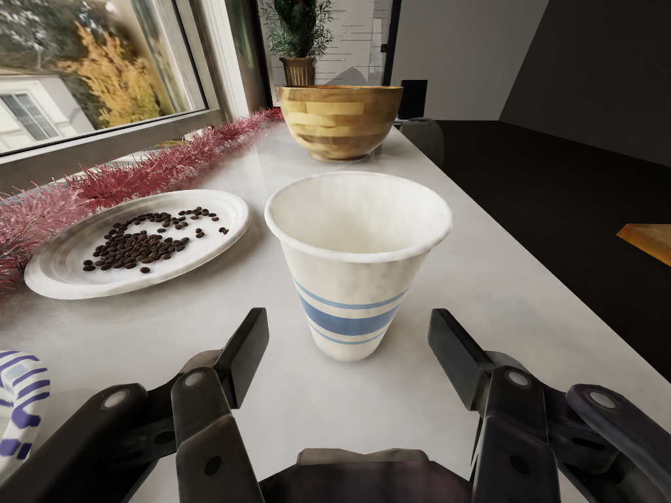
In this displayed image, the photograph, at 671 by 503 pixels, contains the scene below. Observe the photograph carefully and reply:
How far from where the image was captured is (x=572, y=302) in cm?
19.9

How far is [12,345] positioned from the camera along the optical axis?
165 millimetres

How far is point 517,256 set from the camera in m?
0.25

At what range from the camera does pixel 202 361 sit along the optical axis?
77mm

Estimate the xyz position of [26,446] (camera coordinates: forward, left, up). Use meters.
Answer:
(0.092, 0.137, -0.086)

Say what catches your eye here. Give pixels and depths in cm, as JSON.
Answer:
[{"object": "white patterned paper cup", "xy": [365, 238], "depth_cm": 16.0}, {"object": "red tinsel garland", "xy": [58, 213], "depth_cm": 25.9}, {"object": "potted plant", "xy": [299, 31], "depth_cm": 68.7}, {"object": "large wooden bowl", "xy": [325, 118], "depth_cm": 42.1}, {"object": "white plate", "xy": [56, 275], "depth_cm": 20.1}]

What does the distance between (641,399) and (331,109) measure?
1.668 feet

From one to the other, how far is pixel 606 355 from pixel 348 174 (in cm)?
24.0

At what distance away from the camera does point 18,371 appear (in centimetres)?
11.5

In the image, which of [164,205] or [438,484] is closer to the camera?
[438,484]

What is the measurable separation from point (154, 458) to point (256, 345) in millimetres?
42

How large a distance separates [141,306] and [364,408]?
0.21m

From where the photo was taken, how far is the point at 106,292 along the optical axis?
0.18 m

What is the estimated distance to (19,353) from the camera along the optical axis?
0.412ft

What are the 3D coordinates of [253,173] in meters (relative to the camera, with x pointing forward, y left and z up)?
(0.464, 0.182, 0.172)

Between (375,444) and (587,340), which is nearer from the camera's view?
(375,444)

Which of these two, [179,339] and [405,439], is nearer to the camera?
[405,439]

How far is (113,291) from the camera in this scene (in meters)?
0.18
